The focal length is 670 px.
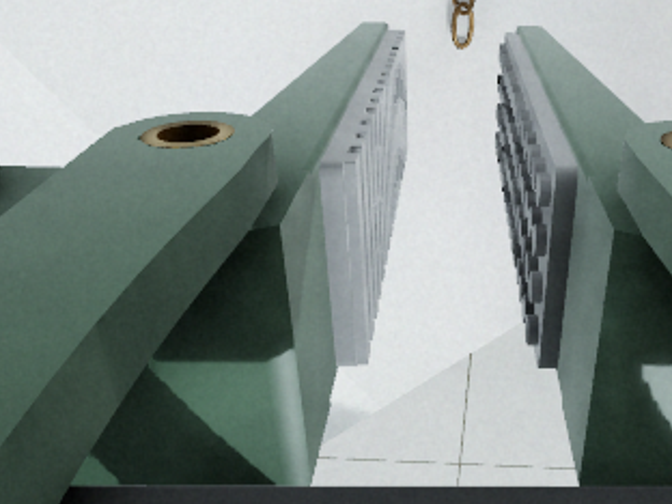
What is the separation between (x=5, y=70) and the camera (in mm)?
178

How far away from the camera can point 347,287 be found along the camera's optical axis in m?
0.063

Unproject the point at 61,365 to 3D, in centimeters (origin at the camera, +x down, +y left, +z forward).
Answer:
(0.4, 0.9, 2.6)

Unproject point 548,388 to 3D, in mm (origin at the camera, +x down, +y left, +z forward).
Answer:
(227, -352, 1066)

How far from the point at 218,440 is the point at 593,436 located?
2.9 centimetres

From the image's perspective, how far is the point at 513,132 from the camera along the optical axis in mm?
85

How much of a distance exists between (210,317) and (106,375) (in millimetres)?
20

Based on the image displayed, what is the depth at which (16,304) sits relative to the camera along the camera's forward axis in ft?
0.097

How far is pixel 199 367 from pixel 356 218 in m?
0.019

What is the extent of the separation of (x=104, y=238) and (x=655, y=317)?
0.112 ft

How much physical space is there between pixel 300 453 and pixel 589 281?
0.027 metres

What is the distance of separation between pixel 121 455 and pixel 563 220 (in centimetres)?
4.0

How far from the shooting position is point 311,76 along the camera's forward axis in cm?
8.3

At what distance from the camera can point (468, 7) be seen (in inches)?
5.83

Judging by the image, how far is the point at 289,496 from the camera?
0.025 meters

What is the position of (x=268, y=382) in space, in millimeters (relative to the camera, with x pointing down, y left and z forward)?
(10, 5, 51)

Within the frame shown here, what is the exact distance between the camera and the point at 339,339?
0.066 m

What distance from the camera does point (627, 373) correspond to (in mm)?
46
